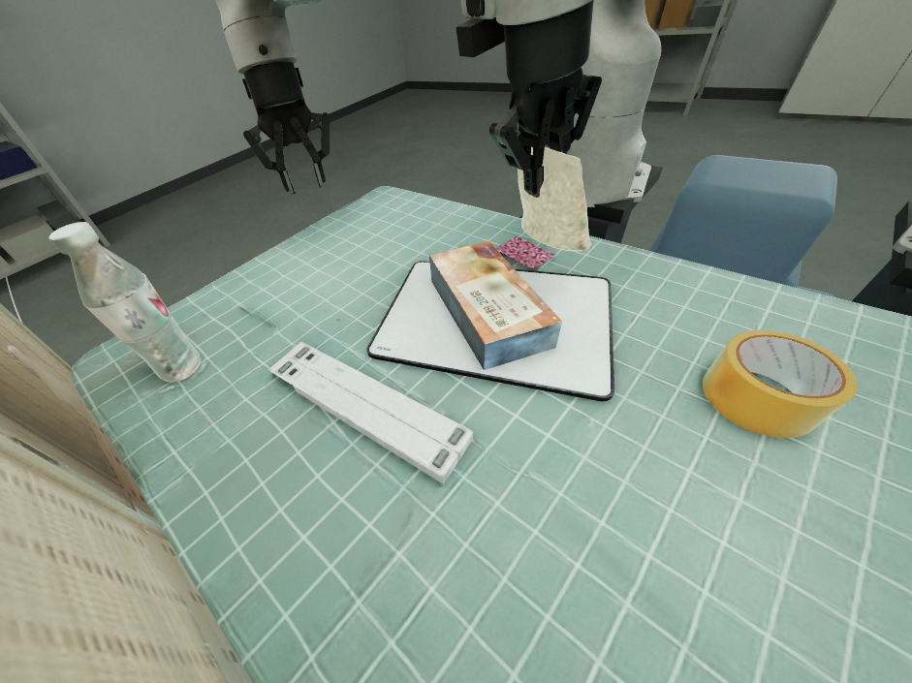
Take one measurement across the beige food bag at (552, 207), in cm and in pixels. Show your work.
True size ~ 12.7 cm
Edge pixels: (545, 147), (558, 248)
Size in the image = sqrt((558 - 545)**2 + (248 - 147)**2) = 102 px
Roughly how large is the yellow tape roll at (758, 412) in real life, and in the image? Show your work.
True size ~ 10.6 cm
Edge pixels: (749, 430), (809, 340)
Size in the image = sqrt((809 - 749)**2 + (430 - 340)**2) = 108 px
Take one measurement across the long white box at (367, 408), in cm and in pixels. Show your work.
True size ~ 6.2 cm
Edge pixels: (355, 429), (383, 383)
Size in the image = sqrt((383 - 355)**2 + (429 - 383)**2) = 54 px
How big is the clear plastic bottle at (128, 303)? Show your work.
True size ~ 19.1 cm
Edge pixels: (75, 252), (197, 369)
Size in the image = sqrt((197 - 75)**2 + (369 - 252)**2) = 169 px
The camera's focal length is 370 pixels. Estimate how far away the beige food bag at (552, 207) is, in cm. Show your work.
Distance from the camera = focal length * true size / size in the image = 370 * 12.7 / 102 = 46.1 cm
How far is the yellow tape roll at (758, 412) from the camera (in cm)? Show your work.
Distance from the camera = focal length * true size / size in the image = 370 * 10.6 / 108 = 36.3 cm
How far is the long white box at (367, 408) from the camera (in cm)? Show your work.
Distance from the camera = focal length * true size / size in the image = 370 * 6.2 / 54 = 42.5 cm
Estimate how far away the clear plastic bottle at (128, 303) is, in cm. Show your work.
Distance from the camera = focal length * true size / size in the image = 370 * 19.1 / 169 = 41.8 cm
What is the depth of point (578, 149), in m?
0.633
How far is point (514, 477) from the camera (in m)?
0.361
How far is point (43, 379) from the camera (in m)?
0.477
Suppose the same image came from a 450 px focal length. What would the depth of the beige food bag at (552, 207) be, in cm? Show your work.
Distance from the camera = focal length * true size / size in the image = 450 * 12.7 / 102 = 56.0 cm
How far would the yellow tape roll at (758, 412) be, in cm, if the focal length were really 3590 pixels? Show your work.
Distance from the camera = focal length * true size / size in the image = 3590 * 10.6 / 108 = 352.4 cm
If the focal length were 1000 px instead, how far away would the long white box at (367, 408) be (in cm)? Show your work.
Distance from the camera = focal length * true size / size in the image = 1000 * 6.2 / 54 = 114.8 cm
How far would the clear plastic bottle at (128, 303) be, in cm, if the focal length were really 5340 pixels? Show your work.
Distance from the camera = focal length * true size / size in the image = 5340 * 19.1 / 169 = 603.5 cm
